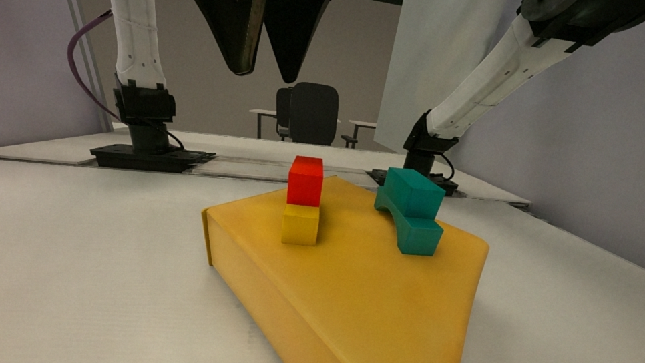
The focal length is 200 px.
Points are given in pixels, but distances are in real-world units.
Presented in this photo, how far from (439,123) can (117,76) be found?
1.918 ft

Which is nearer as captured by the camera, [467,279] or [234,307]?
[467,279]

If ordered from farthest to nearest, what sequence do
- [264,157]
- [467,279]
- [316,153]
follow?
[316,153] > [264,157] > [467,279]

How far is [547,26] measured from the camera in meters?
0.21

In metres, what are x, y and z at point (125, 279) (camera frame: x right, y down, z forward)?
(-0.174, 0.087, 0.170)

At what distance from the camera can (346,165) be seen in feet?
1.98

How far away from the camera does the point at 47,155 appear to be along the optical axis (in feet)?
1.27

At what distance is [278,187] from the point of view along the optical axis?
402 millimetres

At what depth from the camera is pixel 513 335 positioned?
0.551 feet

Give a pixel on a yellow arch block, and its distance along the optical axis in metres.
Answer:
(298, 215), 0.134 metres

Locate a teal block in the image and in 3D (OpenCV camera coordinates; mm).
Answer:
[426, 205], at (78, 19, 149)

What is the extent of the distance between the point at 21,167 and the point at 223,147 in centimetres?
36.4

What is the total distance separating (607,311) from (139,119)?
722 mm

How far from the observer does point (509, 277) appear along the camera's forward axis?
0.773 ft

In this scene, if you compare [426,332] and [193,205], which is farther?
[193,205]

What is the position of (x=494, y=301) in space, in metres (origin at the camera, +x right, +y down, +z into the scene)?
(0.172, 0.122, 0.199)

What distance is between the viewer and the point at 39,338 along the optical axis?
12.3cm

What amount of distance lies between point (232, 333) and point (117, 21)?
0.45m

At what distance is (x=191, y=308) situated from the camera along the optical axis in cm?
15.4

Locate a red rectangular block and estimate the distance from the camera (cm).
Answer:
(310, 191), 14.4 cm
